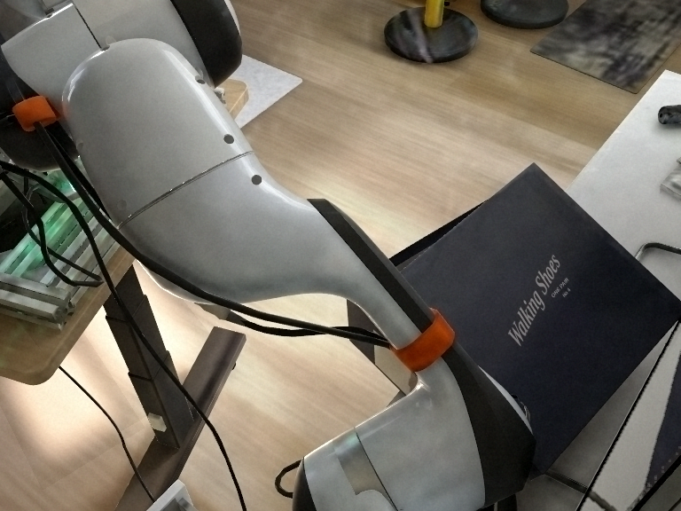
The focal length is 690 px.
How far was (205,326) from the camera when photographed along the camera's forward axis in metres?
1.764

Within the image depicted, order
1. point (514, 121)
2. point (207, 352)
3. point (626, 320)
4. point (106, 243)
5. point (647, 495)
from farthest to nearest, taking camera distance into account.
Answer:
point (514, 121)
point (207, 352)
point (106, 243)
point (626, 320)
point (647, 495)

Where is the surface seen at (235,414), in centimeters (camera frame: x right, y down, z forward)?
(-24.3, 36.8, 159.1)

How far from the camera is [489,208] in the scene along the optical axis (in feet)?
2.897

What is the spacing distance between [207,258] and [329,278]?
0.271 ft

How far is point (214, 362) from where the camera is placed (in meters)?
1.585

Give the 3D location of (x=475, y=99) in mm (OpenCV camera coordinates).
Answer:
(479, -551, 2439)

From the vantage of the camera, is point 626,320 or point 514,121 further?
point 514,121

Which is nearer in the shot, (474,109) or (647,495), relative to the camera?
(647,495)

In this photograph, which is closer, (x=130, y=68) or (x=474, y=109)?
(x=130, y=68)

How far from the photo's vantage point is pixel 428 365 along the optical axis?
47.8 centimetres

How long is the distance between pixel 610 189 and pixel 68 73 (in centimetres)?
97.8

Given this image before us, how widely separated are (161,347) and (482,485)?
887 millimetres

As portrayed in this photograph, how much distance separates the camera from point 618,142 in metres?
1.297

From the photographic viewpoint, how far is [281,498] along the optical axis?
145.7 centimetres

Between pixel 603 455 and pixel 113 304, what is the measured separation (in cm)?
74.6

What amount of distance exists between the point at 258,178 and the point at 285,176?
1703mm

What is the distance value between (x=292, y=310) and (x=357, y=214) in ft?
1.317

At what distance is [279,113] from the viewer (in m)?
2.383

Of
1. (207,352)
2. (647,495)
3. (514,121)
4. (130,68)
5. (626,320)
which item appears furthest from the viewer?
(514,121)

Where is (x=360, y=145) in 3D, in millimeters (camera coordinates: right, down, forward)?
(66, -360, 2263)

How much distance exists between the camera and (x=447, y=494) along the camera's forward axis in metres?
0.472

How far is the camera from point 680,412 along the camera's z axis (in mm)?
403
